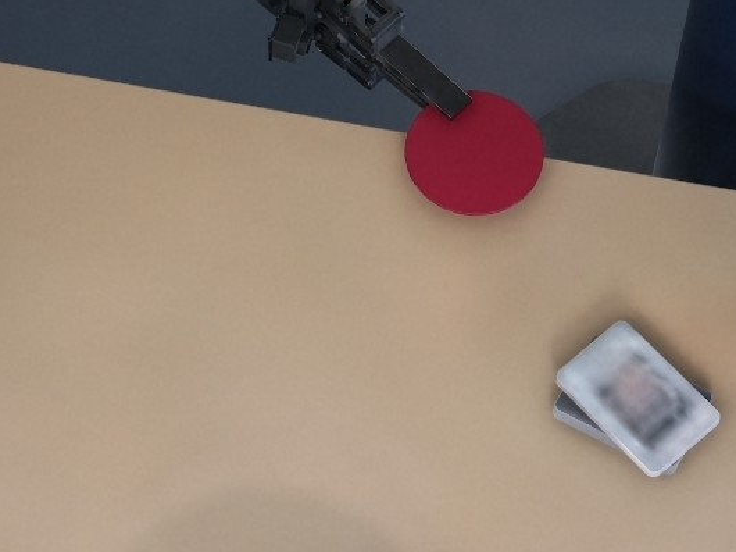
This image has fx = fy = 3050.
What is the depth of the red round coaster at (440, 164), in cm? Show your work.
Physical size ≈ 9.2 cm
Edge pixels: (411, 179), (538, 130)
Apparent size = √((538 - 411)² + (179 - 130)²) = 136 px
Depth = focal length · physical size / apparent size = 3050 · 9.2 / 136 = 206.3 cm
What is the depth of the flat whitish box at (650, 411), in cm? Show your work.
Physical size ≈ 9.3 cm
Edge pixels: (586, 346), (688, 449)
Apparent size = √((688 - 586)² + (449 - 346)²) = 145 px
Depth = focal length · physical size / apparent size = 3050 · 9.3 / 145 = 195.6 cm
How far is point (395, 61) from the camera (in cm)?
203.4
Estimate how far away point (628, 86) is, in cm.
286.7
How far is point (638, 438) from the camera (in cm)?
192.1
